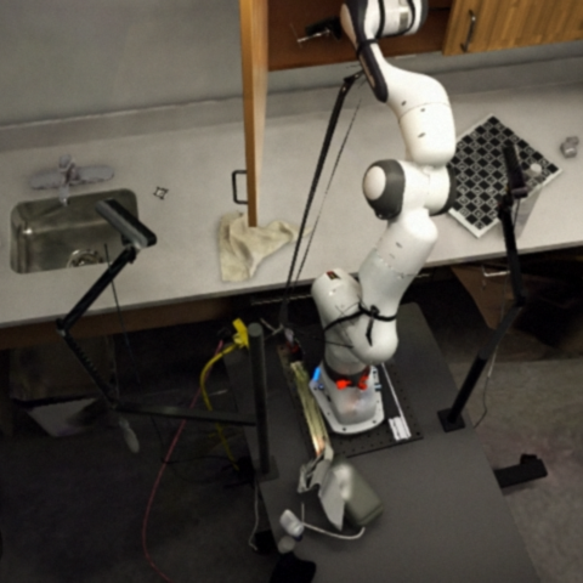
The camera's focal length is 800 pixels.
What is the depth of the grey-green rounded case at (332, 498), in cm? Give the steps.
Real size ~ 21.2 cm
Opposite edges: (300, 466), (364, 530)
Size in pixels = sqrt((364 - 300)**2 + (530 - 466)**2) = 91 px
Distance from the camera = focal length * real size / size in pixels = 800 * 21.2 / 91 = 186.4 cm
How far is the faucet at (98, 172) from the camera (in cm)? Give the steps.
Real size ~ 10.9 cm
Opposite edges: (77, 175), (113, 171)
Size in pixels = sqrt((113 - 77)**2 + (175 - 171)**2) = 36 px
Distance from the camera = focal length * real size / size in pixels = 800 * 10.9 / 36 = 242.2 cm
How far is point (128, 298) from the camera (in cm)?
222.6
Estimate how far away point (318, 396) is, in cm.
208.2
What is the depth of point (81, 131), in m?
2.490
